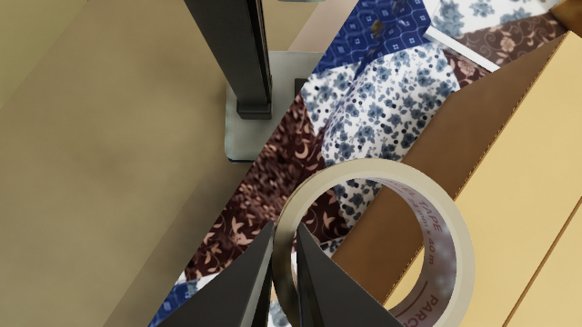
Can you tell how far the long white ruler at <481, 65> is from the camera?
about 30 cm
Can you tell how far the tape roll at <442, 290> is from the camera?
about 10 cm
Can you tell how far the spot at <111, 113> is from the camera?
about 104 cm
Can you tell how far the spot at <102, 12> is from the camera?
about 109 cm
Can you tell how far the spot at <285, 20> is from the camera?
about 112 cm
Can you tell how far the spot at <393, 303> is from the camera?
about 15 cm
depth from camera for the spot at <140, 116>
about 105 cm
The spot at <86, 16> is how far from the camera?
about 108 cm
